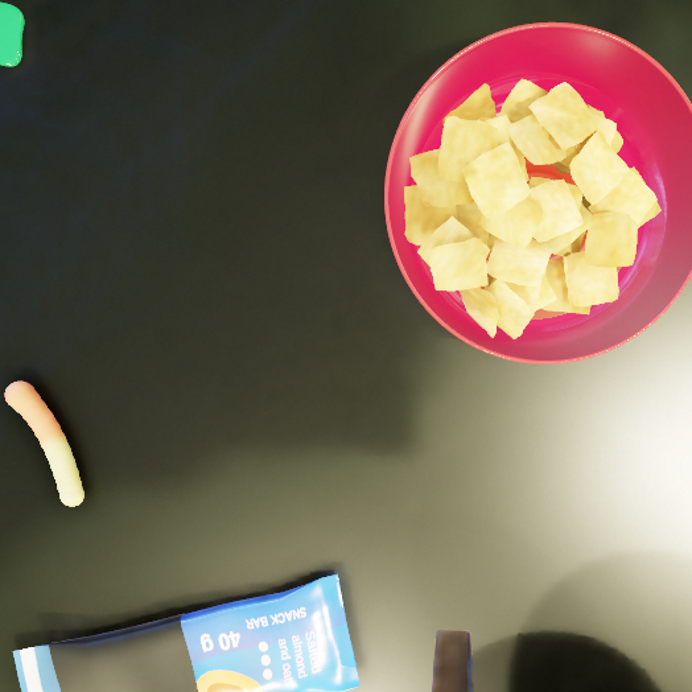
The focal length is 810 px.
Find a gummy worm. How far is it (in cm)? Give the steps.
Location: (42, 431)
Endpoints: (15, 381), (81, 501)
Apparent span = sqrt((81 - 15)**2 + (501 - 381)**2) = 137 px
Real span ~ 5.6 cm
Distance = focal length * real span / apparent span = 810 * 5.6 / 137 = 33.1 cm
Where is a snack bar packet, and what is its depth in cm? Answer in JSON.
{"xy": [155, 680], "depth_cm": 35.0}
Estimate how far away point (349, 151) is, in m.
0.33
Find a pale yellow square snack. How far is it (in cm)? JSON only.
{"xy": [517, 218], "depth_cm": 30.5}
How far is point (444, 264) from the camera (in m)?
0.30
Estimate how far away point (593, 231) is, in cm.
31.9
